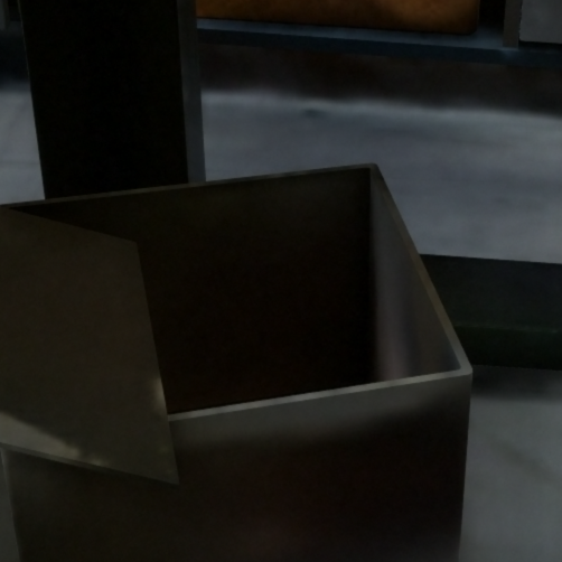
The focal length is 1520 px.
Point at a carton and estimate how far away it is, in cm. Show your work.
Position in the image: (312, 470)
Endpoints: (0, 446), (469, 399)
Size in the image = √((469 - 0)² + (446 - 399)²) = 471 px
Actual size ≈ 18.9 cm
Distance = focal length × actual size / size in the image = 1520 × 18.9 / 471 = 61.0 cm
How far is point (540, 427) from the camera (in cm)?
82.7
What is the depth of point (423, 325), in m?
0.693
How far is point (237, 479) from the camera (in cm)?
62.7
